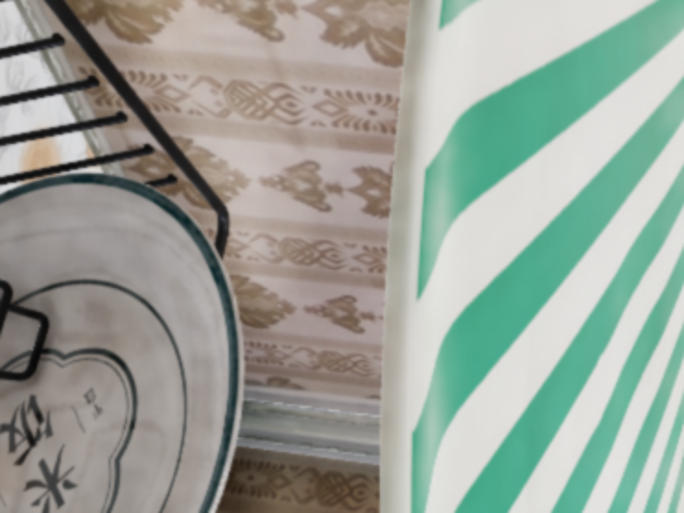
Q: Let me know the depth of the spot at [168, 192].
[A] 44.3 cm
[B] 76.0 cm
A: B
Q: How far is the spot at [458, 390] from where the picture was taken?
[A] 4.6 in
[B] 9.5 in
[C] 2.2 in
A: A
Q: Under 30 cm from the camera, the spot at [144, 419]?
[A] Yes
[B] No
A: B
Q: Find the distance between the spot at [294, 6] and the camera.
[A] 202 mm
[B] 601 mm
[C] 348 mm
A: B
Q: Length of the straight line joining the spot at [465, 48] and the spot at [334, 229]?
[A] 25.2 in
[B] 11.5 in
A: A
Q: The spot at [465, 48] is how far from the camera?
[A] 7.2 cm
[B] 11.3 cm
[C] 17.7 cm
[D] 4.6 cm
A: B
